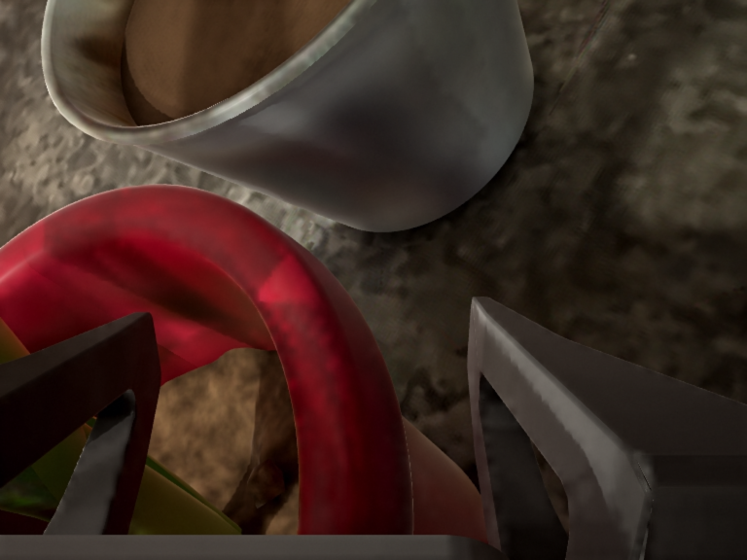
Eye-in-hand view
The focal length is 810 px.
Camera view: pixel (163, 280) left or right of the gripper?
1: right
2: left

2

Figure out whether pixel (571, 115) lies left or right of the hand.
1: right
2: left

1

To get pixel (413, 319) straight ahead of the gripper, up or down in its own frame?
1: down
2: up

1

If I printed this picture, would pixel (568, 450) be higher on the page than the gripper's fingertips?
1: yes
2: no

2

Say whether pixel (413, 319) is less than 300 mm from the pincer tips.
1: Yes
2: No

1

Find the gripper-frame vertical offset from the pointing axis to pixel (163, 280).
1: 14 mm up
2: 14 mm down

2

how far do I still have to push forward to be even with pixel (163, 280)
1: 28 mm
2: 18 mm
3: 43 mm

3

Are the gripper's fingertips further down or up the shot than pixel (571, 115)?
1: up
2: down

2

